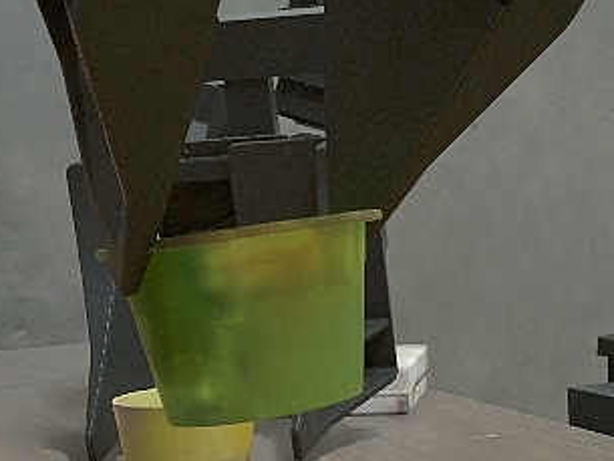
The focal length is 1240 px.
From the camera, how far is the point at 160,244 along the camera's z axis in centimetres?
22.5

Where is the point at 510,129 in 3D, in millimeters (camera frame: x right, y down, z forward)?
(185, -92, 1122)

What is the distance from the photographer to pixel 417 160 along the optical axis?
24.1 cm

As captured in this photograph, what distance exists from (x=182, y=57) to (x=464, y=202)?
36.74 inches

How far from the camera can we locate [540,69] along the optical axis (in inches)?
44.57

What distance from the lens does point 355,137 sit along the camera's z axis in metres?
0.254

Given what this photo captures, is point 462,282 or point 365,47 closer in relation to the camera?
point 365,47

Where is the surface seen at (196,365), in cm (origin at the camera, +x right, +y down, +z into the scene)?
(-2.0, 2.5, 23.1)

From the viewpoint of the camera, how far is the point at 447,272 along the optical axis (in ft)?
3.618

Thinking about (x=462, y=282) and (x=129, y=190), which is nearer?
(x=129, y=190)

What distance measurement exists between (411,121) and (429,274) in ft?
2.839

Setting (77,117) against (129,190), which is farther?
(77,117)

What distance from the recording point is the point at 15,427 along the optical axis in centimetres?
58.6

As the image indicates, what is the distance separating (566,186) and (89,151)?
0.954 m

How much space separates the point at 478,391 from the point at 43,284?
1.288 ft

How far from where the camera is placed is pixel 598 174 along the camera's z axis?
3.789 feet

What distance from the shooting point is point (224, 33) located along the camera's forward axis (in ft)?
1.719
